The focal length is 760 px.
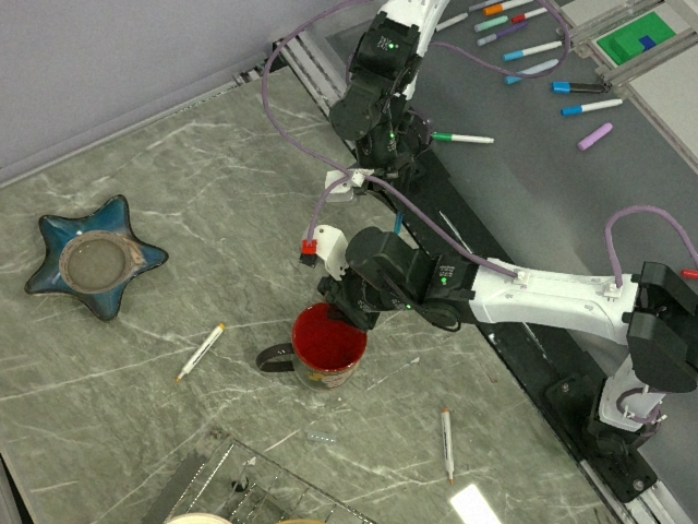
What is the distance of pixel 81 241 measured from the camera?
123.0 centimetres

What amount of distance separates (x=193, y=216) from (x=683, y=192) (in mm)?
882

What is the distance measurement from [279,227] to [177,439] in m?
0.384

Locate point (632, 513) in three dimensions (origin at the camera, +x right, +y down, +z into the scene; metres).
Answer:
(0.423, 0.376, 1.141)

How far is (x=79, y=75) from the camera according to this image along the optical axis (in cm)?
126.7

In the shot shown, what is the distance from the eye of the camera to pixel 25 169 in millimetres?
1326

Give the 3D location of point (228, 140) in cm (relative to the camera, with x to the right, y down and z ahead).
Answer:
(-21.4, -21.6, 135.4)

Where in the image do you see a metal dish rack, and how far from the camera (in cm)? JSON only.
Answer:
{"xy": [180, 489], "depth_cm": 69.9}

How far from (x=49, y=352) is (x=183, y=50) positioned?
22.56 inches

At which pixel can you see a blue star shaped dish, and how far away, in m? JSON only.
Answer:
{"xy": [110, 243], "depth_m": 1.239}

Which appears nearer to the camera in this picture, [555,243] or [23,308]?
[23,308]

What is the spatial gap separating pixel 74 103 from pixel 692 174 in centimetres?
111.9

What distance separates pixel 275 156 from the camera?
1349 millimetres

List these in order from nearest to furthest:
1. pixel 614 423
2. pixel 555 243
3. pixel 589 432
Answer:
pixel 614 423 → pixel 589 432 → pixel 555 243

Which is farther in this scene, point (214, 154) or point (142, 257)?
point (214, 154)

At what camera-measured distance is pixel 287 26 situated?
58.00 inches

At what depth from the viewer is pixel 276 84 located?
55.67 inches

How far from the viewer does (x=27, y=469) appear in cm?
109.3

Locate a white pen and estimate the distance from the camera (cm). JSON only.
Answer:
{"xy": [195, 358], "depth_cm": 117.2}

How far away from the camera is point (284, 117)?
4.544ft

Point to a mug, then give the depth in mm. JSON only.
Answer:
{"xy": [322, 338], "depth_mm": 1187}
